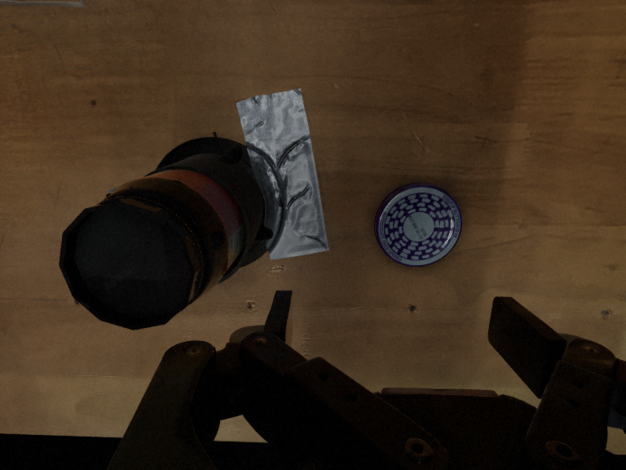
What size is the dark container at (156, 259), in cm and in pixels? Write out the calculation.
Real span ≈ 9.1 cm
Edges: (77, 301), (227, 191)
Span in the image = √((227 − 77)² + (301 − 191)²) = 186 px
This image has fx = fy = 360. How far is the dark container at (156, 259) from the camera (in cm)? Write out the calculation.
Distance = focal length × real span ÷ span in the image = 360 × 9.1 ÷ 186 = 17.6 cm
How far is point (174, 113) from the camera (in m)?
0.269
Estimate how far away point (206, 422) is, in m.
0.095
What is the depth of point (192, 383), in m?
0.089
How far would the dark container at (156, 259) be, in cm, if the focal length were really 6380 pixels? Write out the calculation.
Distance = focal length × real span ÷ span in the image = 6380 × 9.1 ÷ 186 = 312.1 cm
